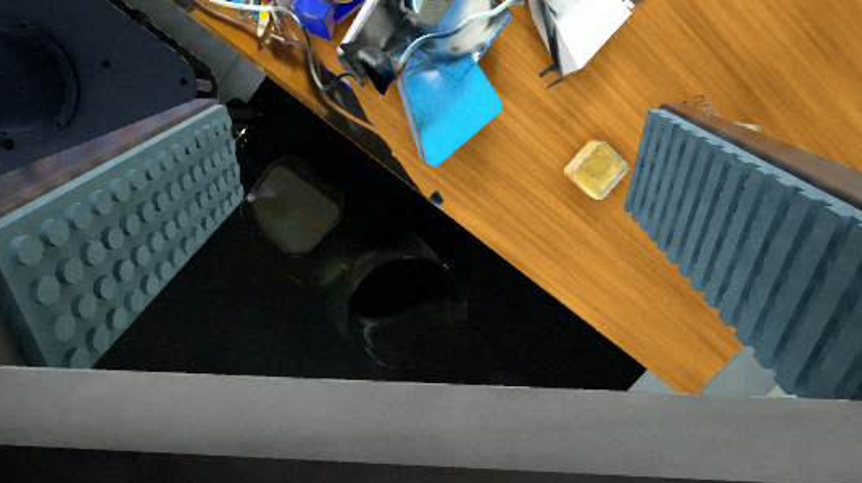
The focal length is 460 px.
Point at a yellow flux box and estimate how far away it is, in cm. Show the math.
Pixel: (593, 171)
Edge pixels: (579, 188), (613, 150)
Size in the image = √((613 - 579)² + (188 - 150)²) = 51 px
Physical size ≈ 5.9 cm
Distance = focal length · physical size / size in the image = 460 · 5.9 / 51 = 53.2 cm
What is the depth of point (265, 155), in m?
1.08
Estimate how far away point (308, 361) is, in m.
1.23
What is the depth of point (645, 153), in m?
0.09
